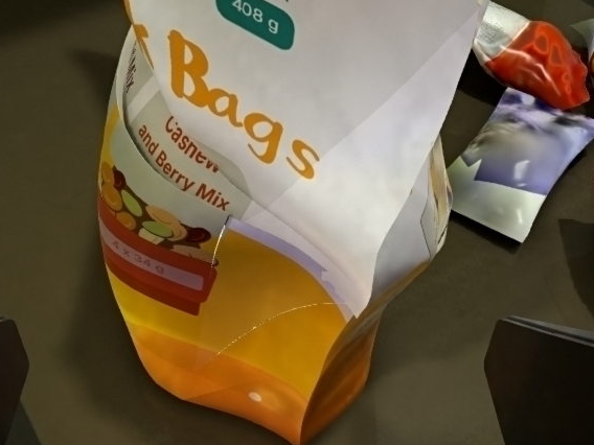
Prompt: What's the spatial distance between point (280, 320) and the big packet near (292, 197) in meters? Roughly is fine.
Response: Approx. 0.08 metres.

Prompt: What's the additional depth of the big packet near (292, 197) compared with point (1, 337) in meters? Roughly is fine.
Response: Approx. 0.09 metres.

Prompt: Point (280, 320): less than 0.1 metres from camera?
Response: No.

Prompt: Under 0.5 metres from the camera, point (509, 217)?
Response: Yes.

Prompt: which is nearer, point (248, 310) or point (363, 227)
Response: Point (363, 227).

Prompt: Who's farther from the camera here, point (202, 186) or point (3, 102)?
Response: Point (3, 102).

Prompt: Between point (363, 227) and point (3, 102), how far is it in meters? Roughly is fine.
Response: Approx. 0.34 metres.

